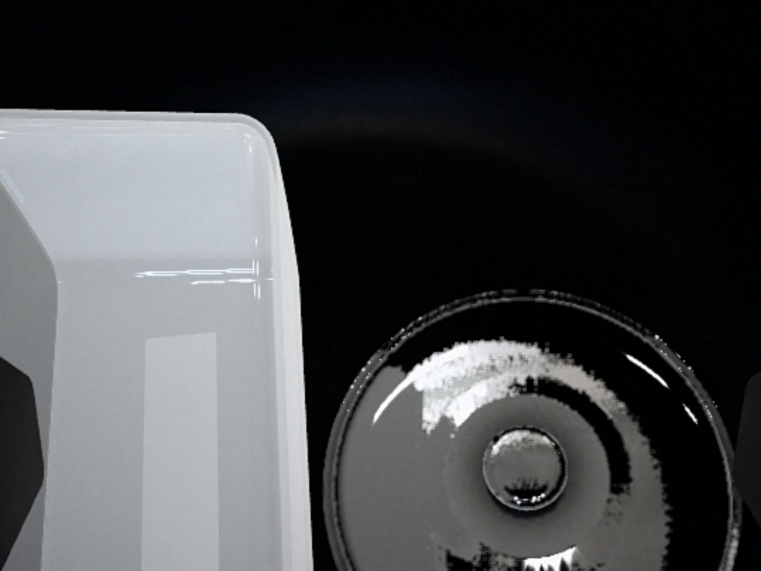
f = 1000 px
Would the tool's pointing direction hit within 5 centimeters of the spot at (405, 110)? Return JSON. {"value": true}
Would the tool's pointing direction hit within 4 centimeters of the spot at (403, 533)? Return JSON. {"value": false}
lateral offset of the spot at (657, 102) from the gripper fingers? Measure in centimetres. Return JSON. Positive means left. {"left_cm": -6.8}
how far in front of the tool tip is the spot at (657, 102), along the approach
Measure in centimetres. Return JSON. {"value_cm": 14.3}
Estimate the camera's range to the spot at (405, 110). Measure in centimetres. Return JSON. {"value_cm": 26.7}
